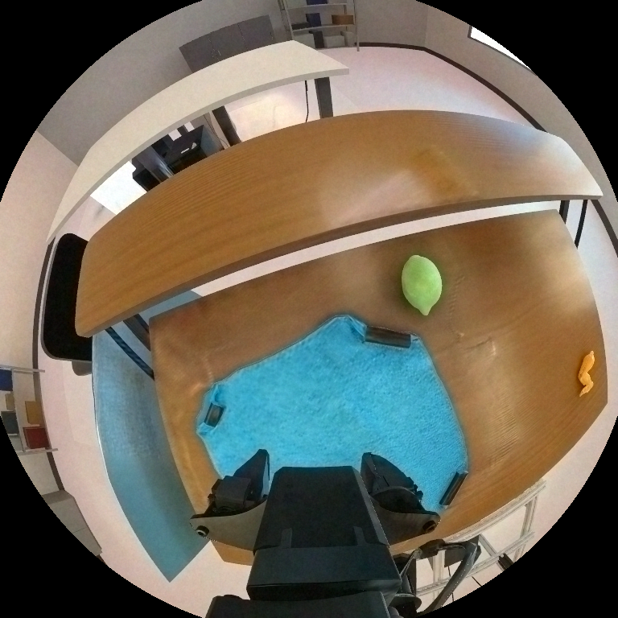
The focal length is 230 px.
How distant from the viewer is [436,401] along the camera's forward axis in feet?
0.673

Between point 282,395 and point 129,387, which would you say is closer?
point 282,395

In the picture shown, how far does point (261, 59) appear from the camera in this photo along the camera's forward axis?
52.2 centimetres

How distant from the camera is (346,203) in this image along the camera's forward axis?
13.2cm

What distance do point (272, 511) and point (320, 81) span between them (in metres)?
0.924

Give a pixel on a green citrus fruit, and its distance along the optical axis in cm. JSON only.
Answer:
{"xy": [417, 292], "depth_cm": 20.1}

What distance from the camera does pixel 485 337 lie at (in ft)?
0.694

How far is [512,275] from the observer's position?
0.219m

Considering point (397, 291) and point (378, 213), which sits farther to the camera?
point (397, 291)

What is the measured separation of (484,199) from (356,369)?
19.9cm

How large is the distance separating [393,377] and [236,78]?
1.002 m

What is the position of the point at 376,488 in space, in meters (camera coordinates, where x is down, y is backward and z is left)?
(0.082, -0.077, -0.031)

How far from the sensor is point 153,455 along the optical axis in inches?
11.16

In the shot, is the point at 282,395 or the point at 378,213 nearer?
the point at 378,213

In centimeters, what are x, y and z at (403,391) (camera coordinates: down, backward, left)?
(8.8, -21.4, -10.0)

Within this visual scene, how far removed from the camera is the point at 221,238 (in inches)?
5.51

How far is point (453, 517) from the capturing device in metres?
0.161

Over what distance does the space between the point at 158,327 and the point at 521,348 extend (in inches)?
19.83
